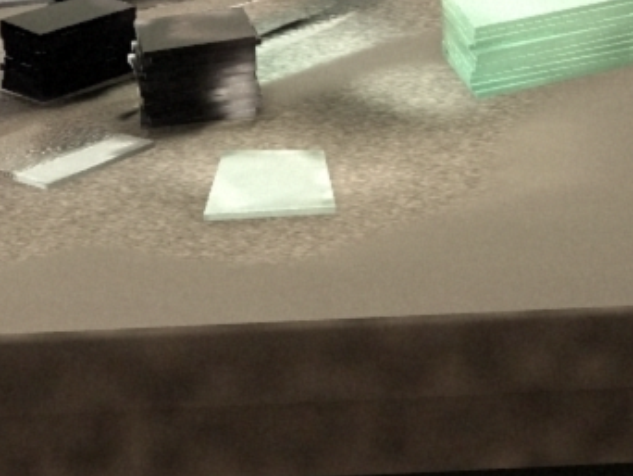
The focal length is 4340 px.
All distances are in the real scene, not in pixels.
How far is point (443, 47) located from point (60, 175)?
290 millimetres

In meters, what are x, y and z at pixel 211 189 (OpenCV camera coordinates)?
(-0.058, -0.026, 2.387)

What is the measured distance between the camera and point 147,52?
245.9cm

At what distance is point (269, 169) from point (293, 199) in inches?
1.75

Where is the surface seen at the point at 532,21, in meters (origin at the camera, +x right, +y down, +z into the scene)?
(0.125, -0.126, 2.520)

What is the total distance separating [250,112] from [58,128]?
0.369 feet

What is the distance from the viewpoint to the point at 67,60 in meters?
2.521

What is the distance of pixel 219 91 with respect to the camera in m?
2.484

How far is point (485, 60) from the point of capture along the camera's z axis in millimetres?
2514

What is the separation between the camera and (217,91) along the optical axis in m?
2.484

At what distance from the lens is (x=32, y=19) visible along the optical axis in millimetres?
2524

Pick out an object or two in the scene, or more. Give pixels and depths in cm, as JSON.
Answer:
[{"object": "pale green square", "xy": [278, 184], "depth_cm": 239.4}]

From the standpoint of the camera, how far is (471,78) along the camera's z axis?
251.7 centimetres

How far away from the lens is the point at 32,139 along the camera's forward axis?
96.69 inches
